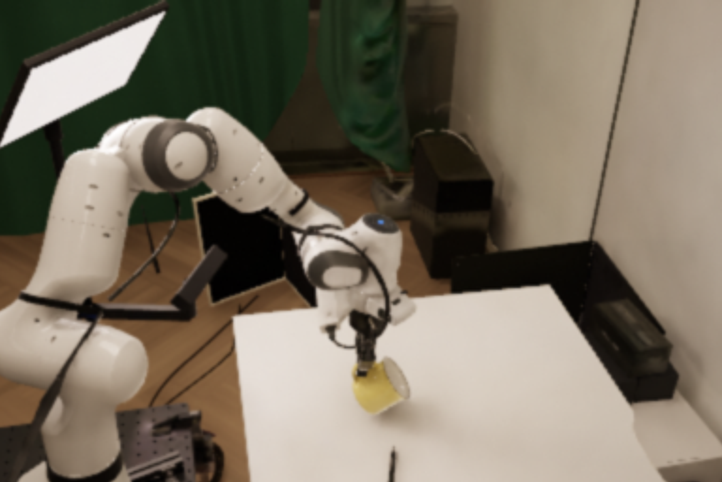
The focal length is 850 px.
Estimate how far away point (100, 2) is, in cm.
306.5
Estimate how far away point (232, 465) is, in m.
2.62
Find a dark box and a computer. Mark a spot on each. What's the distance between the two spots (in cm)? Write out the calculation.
Dark box: pixel (628, 345), depth ~ 200.2 cm
Computer: pixel (454, 191), depth ~ 322.7 cm
Offset in the image plane ~ 53.4 cm
Depth offset = 322.7 - 200.2 = 122.5 cm
Distance = sqrt(offset in the image plane**2 + depth offset**2) = sqrt(53.4**2 + 122.5**2) = 133.6 cm
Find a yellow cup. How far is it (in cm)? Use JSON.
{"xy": [378, 383], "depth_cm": 169.7}
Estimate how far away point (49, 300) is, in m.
1.20
